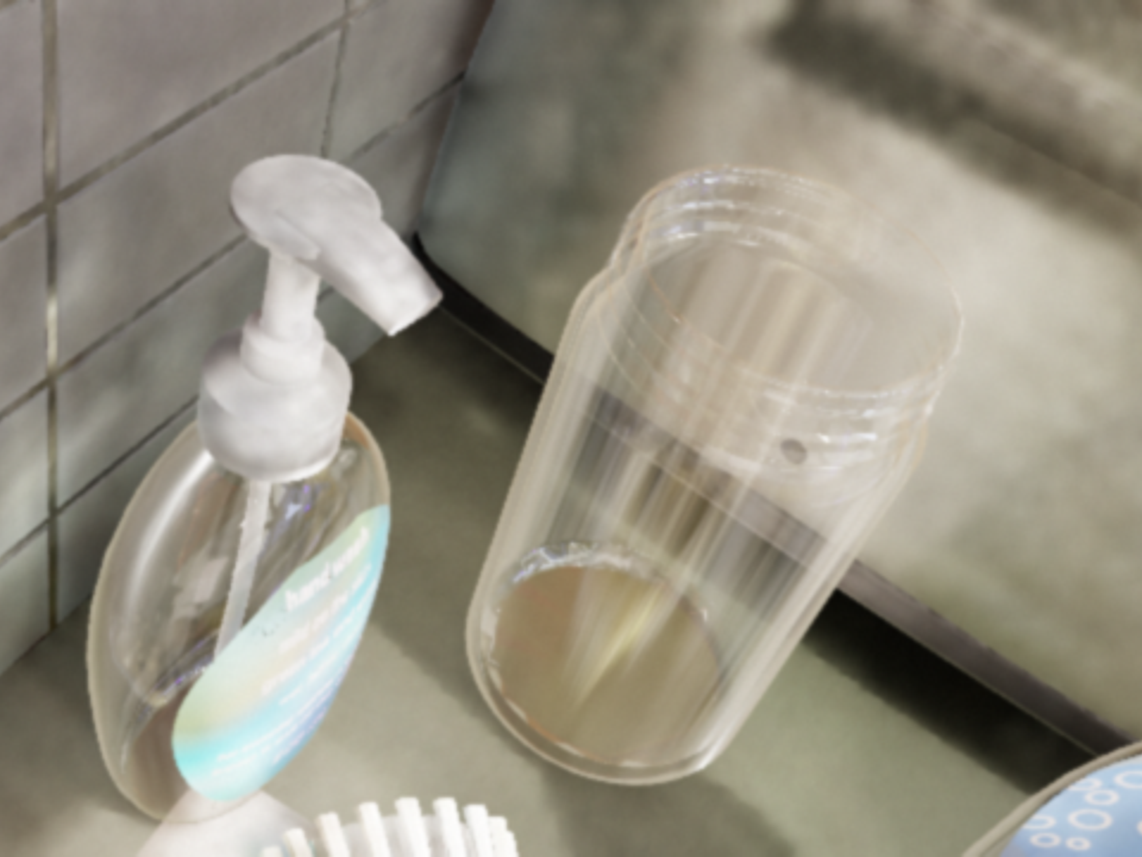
**Question:** I'm trying to figure out if the clear container or the hand soap bottle near x=220, y=696 is closer to the camera. Which?
**Answer:** the hand soap bottle

**Question:** How wide does the hand have to open to take the clear container?
**Answer:** approx. 0.078 m

**Question:** In the real world, how long is the clear container?
**Answer:** approx. 0.157 m

**Question:** How far off is the hand soap bottle near x=220, y=696 from the clear container near x=731, y=317?
**Answer:** approx. 0.157 m

